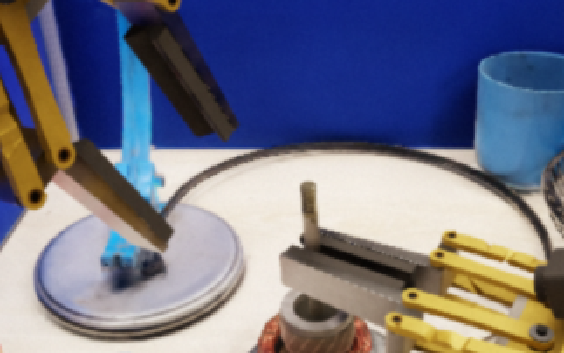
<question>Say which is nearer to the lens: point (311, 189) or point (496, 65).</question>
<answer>point (311, 189)</answer>
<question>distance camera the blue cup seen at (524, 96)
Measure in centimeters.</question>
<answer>66 cm</answer>
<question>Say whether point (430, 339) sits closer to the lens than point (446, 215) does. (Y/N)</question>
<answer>Y</answer>
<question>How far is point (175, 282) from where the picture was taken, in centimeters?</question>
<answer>57 cm</answer>
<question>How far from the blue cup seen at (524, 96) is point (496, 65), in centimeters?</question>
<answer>10 cm</answer>
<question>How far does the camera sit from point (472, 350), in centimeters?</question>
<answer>29 cm</answer>
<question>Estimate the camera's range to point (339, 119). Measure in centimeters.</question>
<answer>80 cm</answer>
